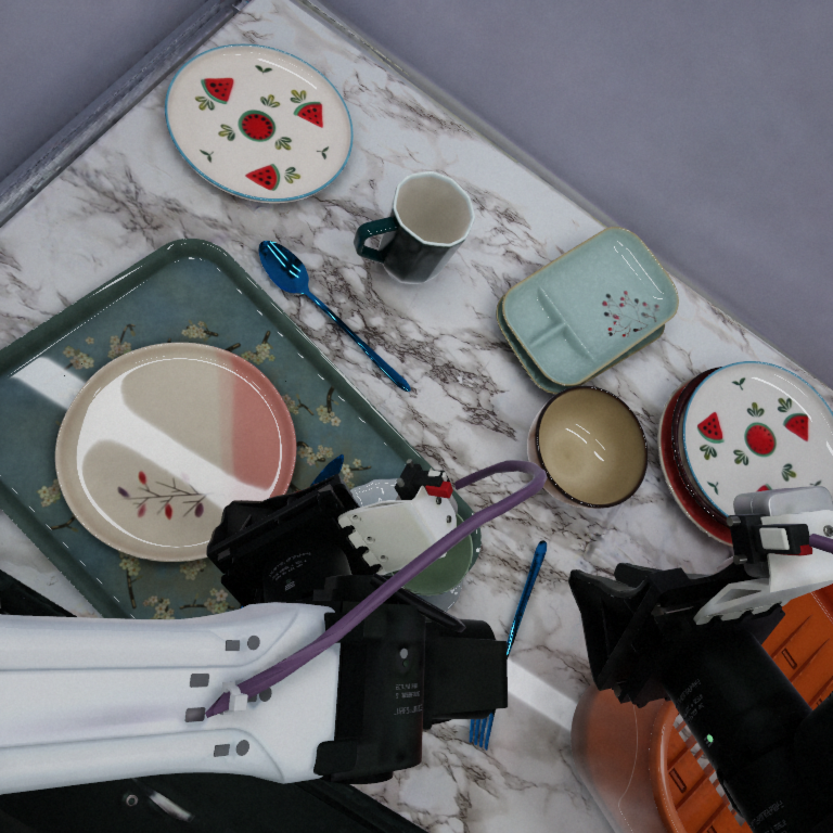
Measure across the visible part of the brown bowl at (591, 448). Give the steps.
Physical span ≈ 13.0 cm
Opposite edges: (558, 392), (618, 504)
Span in pixels = √((618 − 558)² + (504 − 392)²) = 127 px
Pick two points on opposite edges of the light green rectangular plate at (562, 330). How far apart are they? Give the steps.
Physical span ≈ 13.6 cm
Opposite edges: (557, 257), (624, 352)
Span in pixels = √((624 − 557)² + (352 − 257)²) = 116 px
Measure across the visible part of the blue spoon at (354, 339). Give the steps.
Physical span ≈ 22.1 cm
Opposite edges: (259, 244), (406, 391)
Span in pixels = √((406 − 259)² + (391 − 244)²) = 208 px
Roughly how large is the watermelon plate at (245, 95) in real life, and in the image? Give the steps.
Physical span ≈ 20.5 cm
Opposite edges: (172, 80), (344, 166)
Span in pixels = √((344 − 172)² + (166 − 80)²) = 192 px
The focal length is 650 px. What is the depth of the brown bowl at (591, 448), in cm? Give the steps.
Distance from the camera = focal length × physical span ÷ span in pixels = 650 × 13.0 ÷ 127 = 66.5 cm
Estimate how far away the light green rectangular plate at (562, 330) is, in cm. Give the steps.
Distance from the camera = focal length × physical span ÷ span in pixels = 650 × 13.6 ÷ 116 = 76.2 cm
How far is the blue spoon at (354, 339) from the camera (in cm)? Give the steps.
Distance from the camera = focal length × physical span ÷ span in pixels = 650 × 22.1 ÷ 208 = 69.1 cm
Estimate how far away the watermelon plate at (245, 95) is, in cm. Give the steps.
Distance from the camera = focal length × physical span ÷ span in pixels = 650 × 20.5 ÷ 192 = 69.4 cm
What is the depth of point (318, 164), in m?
0.746
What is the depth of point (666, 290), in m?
0.789
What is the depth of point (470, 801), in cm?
60.6
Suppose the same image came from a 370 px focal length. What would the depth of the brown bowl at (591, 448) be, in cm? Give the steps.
Distance from the camera = focal length × physical span ÷ span in pixels = 370 × 13.0 ÷ 127 = 37.9 cm
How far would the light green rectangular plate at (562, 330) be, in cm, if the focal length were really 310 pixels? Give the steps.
Distance from the camera = focal length × physical span ÷ span in pixels = 310 × 13.6 ÷ 116 = 36.3 cm
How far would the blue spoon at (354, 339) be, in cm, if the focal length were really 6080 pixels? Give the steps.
Distance from the camera = focal length × physical span ÷ span in pixels = 6080 × 22.1 ÷ 208 = 646.0 cm
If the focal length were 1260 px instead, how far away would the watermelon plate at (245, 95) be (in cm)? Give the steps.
Distance from the camera = focal length × physical span ÷ span in pixels = 1260 × 20.5 ÷ 192 = 134.5 cm
